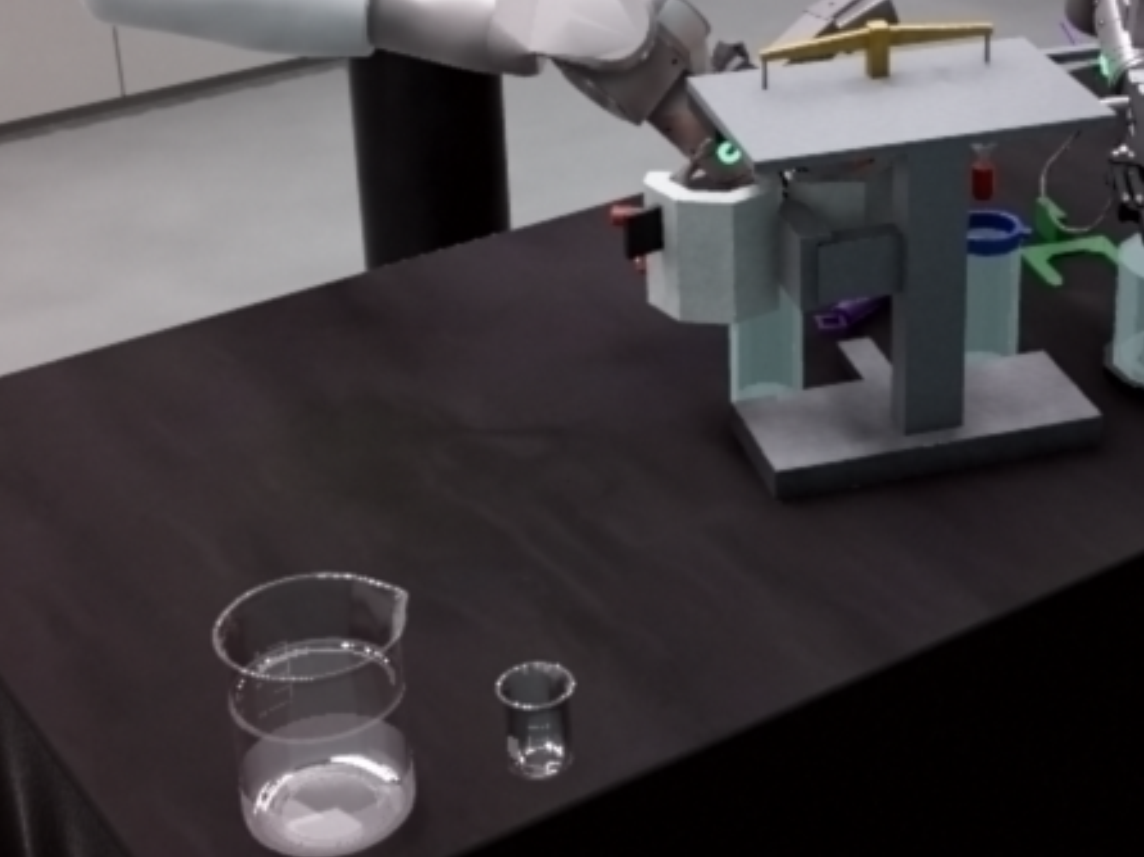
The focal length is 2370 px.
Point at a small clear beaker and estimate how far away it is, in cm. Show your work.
Position in the image: (534, 722)
Edge pixels: (536, 661), (536, 779)
Apparent size = 779 - 661 = 118 px
Physical size ≈ 6.0 cm
Depth = focal length * physical size / apparent size = 2370 * 6.0 / 118 = 120.5 cm
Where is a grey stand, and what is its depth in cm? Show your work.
Position in the image: (919, 157)
Edge pixels: (839, 33), (916, 474)
Apparent size = sqrt((916 - 839)^2 + (474 - 33)^2) = 448 px
Physical size ≈ 28.1 cm
Depth = focal length * physical size / apparent size = 2370 * 28.1 / 448 = 148.7 cm
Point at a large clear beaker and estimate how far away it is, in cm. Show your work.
Position in the image: (337, 794)
Edge pixels: (308, 574), (320, 856)
Apparent size = sqrt((320 - 308)^2 + (856 - 574)^2) = 282 px
Physical size ≈ 13.8 cm
Depth = focal length * physical size / apparent size = 2370 * 13.8 / 282 = 116.0 cm
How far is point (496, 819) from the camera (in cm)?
118.9
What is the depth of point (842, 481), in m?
1.475
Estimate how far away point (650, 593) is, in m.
1.374
